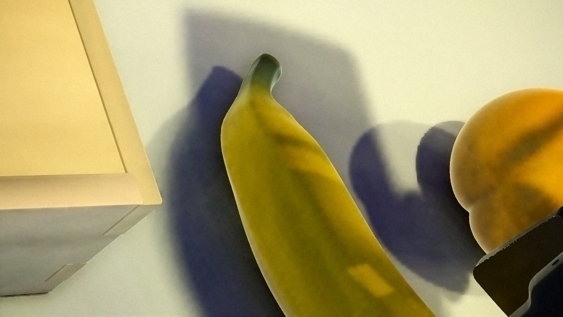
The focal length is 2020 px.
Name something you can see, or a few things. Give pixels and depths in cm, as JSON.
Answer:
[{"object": "yellow banana", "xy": [302, 255], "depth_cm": 56.4}]

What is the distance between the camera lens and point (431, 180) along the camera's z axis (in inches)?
25.91

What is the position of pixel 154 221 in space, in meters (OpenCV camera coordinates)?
(-0.036, 0.018, 0.574)

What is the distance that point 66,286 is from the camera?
54.2cm

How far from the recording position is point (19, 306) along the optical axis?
0.53 m

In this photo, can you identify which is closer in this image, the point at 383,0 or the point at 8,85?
the point at 8,85

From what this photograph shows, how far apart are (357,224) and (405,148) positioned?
8.9 centimetres

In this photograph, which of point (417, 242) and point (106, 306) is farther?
point (417, 242)

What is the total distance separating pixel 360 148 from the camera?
644mm

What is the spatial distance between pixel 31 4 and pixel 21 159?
0.156 ft

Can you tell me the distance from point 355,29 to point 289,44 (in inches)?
1.33

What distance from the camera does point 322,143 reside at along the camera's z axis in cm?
63.4

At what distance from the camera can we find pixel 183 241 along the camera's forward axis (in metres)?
0.58

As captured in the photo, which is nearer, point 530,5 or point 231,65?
point 231,65

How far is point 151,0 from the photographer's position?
0.62 meters

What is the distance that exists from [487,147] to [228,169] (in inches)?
3.71

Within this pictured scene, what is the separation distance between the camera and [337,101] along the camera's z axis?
0.65 metres

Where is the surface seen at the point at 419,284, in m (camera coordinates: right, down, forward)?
(0.043, 0.039, 0.630)
